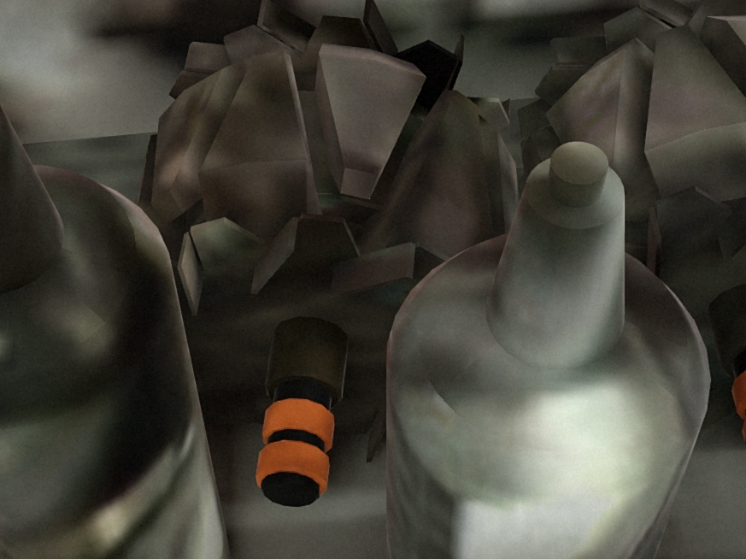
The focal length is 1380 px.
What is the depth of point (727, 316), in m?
0.29
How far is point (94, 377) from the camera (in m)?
0.22
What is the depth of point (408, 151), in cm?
29.8
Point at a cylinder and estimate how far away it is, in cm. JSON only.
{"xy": [512, 433], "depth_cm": 21.4}
